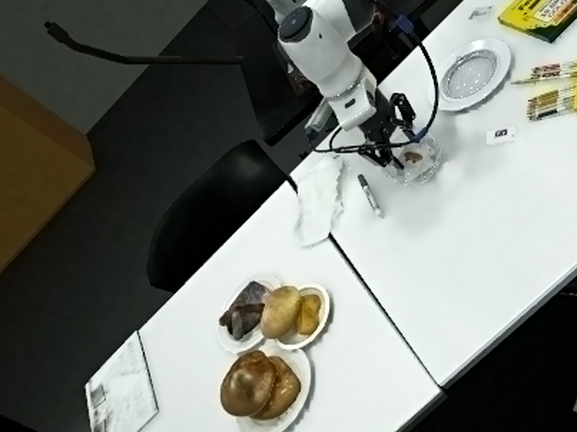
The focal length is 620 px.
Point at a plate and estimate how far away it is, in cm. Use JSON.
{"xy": [299, 362], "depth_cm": 116.9}
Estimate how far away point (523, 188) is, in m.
1.065
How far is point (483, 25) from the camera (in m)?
1.355
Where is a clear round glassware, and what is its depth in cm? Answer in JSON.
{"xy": [473, 65], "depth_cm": 125.2}
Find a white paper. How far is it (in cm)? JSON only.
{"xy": [327, 188], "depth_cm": 138.6}
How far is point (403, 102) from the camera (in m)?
1.156
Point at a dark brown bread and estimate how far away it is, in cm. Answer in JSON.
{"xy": [242, 322], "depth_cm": 130.3}
